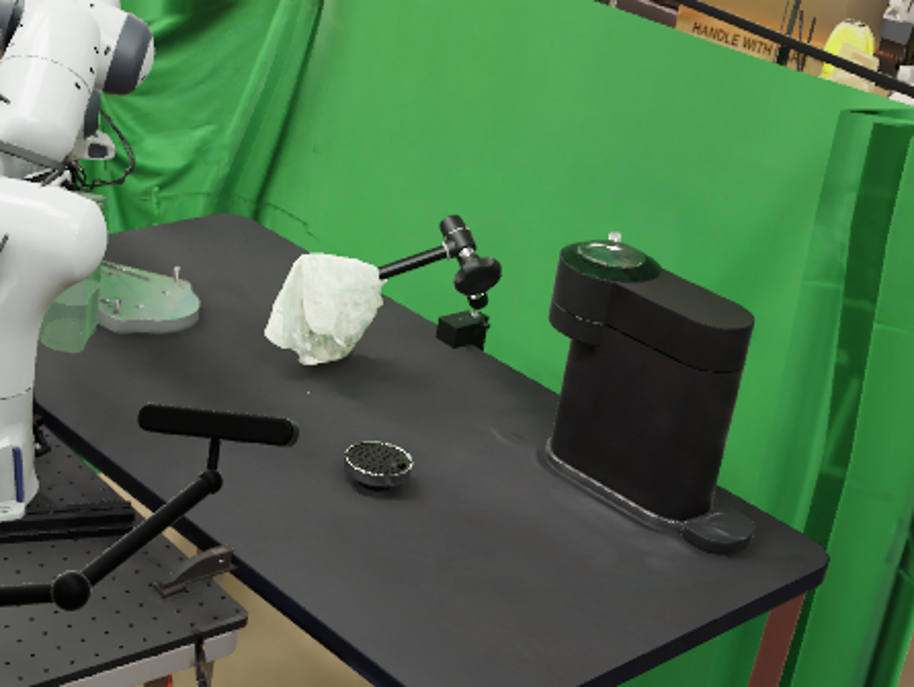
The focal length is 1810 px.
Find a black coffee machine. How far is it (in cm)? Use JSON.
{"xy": [675, 400], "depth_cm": 230.8}
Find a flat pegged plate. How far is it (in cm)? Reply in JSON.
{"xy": [144, 290], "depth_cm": 277.8}
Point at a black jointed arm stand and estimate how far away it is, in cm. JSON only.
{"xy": [474, 281], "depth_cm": 258.0}
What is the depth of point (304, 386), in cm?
260.4
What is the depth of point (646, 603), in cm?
219.5
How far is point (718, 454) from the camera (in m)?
2.339
